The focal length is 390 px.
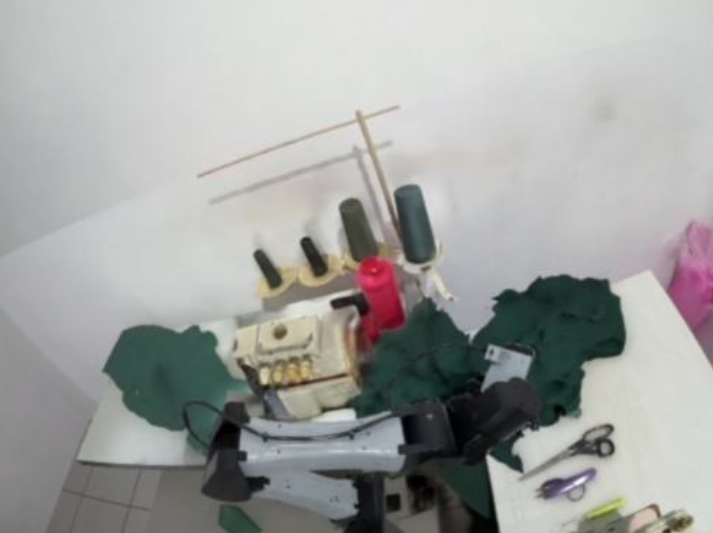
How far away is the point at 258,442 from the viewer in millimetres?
396

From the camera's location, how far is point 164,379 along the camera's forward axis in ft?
3.56

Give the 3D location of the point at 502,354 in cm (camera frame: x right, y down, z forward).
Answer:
(20.3, 12.6, 51.3)

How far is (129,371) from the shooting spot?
44.71 inches

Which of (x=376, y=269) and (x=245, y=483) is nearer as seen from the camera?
(x=245, y=483)

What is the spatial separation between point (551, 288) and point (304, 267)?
0.66 meters

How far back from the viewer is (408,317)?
3.375ft

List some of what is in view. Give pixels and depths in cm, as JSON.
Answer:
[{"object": "purple thread snips", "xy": [561, 486], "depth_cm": 58.5}, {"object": "pink plastic bag", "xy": [697, 299], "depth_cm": 112.2}, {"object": "overlock thread stand", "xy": [262, 291], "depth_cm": 106.9}, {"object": "dark green fabric", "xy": [564, 289], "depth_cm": 86.5}]

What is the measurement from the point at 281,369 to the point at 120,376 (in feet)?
2.39

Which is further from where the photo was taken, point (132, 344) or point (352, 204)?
point (132, 344)

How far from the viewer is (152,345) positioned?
1.21m

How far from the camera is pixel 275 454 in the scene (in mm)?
389

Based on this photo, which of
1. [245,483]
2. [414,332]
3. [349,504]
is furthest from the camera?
[414,332]

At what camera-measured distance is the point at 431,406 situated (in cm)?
44.2

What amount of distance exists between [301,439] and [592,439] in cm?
58.5

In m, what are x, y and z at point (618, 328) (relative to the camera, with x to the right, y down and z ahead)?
(0.595, 0.161, 0.754)

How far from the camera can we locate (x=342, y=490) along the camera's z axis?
54.8 centimetres

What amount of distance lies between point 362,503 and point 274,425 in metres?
0.27
